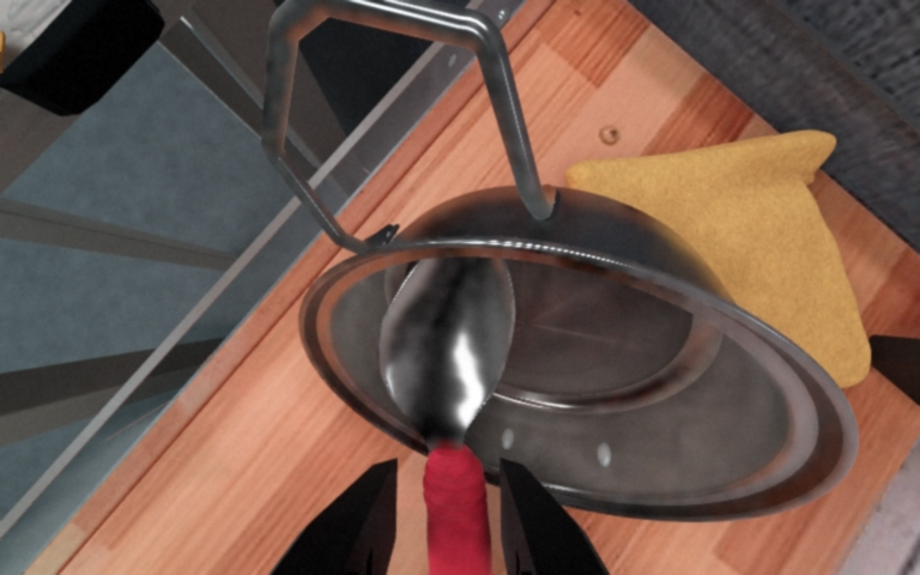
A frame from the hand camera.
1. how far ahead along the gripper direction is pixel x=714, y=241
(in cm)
approx. 0.9 cm
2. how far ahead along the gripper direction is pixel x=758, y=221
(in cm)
approx. 0.9 cm
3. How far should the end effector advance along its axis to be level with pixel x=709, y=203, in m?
approx. 0.009 m
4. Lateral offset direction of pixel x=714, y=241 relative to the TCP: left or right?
right
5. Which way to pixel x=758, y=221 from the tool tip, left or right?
right
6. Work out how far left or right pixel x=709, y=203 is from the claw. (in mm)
102 mm to the right
